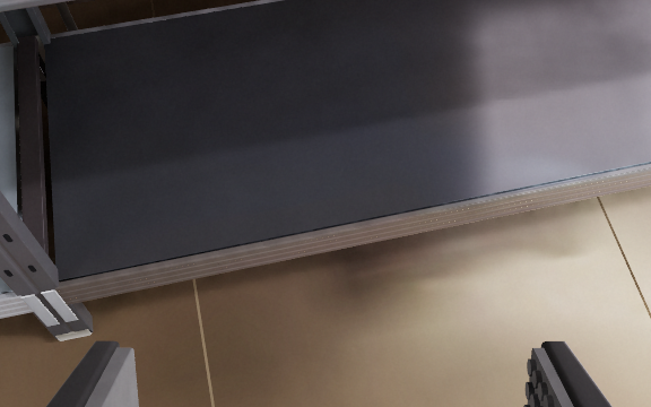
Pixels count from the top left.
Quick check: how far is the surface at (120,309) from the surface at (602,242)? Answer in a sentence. In the real scene, the surface at (120,309) and the surface at (602,242) are separated by 68.5 cm, point to point.
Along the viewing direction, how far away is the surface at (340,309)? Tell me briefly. The surface at (340,309) sits 109.2 cm from the camera.
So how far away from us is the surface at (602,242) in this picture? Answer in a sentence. The z-distance from the camera to the surface at (602,242) is 113.5 cm.
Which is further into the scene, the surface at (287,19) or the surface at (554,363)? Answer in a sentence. Depth comparison of the surface at (287,19) and the surface at (554,363): the farther is the surface at (287,19).
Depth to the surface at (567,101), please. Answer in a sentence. The distance from the camera to the surface at (567,101) comes out to 106.4 cm.
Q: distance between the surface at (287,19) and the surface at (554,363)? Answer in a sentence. In the real scene, the surface at (287,19) and the surface at (554,363) are separated by 104.4 cm, point to point.
